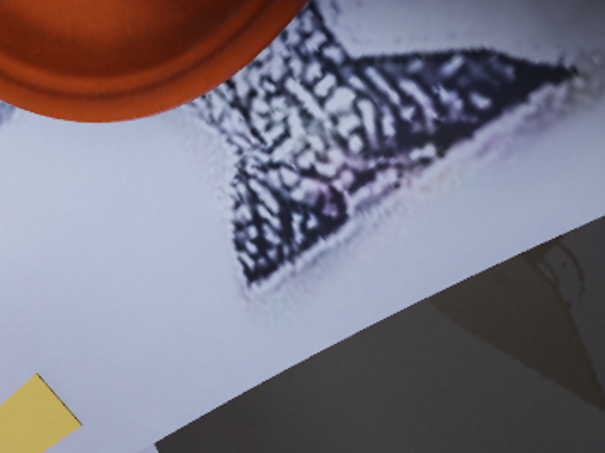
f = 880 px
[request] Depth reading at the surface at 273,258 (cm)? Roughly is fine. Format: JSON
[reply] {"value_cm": 17}
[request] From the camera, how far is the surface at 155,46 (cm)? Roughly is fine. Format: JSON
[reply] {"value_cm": 15}
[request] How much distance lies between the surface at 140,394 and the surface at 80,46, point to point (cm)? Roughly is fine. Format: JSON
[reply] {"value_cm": 8}
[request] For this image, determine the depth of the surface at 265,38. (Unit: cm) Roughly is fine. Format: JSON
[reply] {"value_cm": 13}
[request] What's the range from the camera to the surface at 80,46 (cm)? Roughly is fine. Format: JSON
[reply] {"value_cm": 16}
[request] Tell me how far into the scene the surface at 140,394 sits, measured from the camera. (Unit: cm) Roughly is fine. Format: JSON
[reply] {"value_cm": 21}
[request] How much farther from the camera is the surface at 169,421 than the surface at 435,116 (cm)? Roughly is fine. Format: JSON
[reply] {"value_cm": 6}
